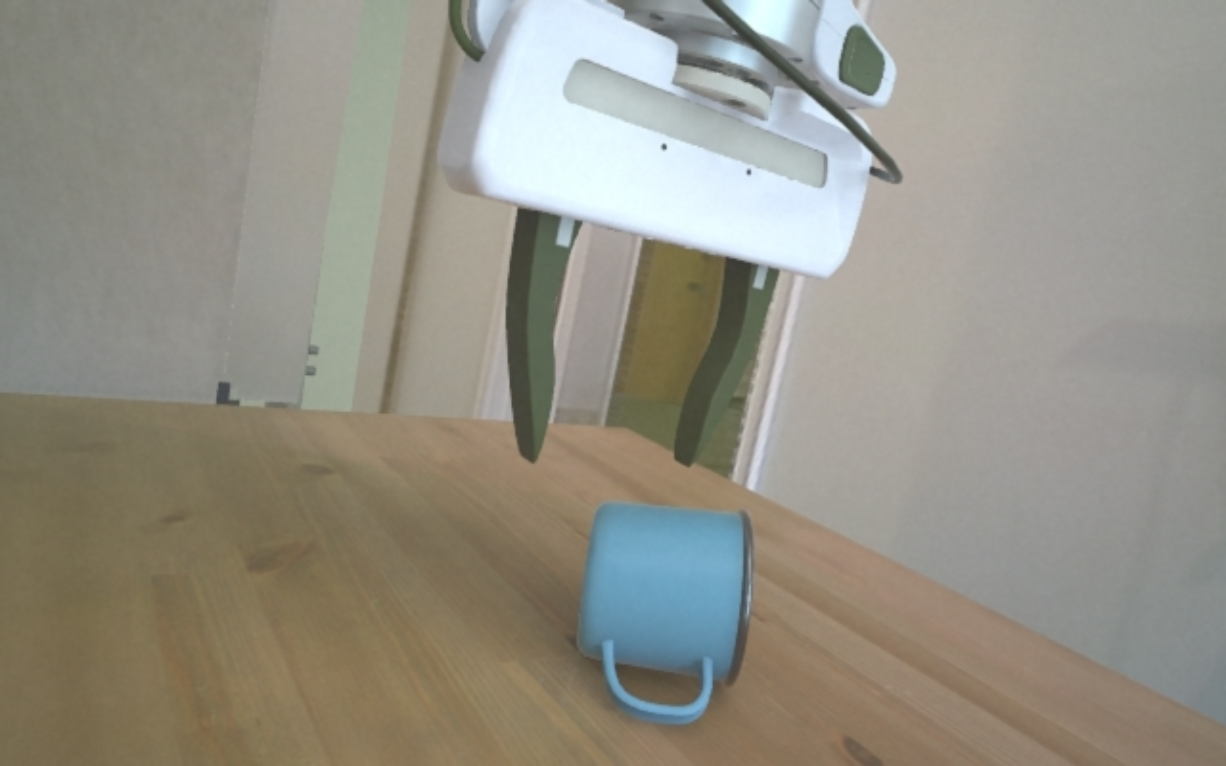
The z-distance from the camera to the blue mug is 0.38 m.
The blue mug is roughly 0.08 m across.
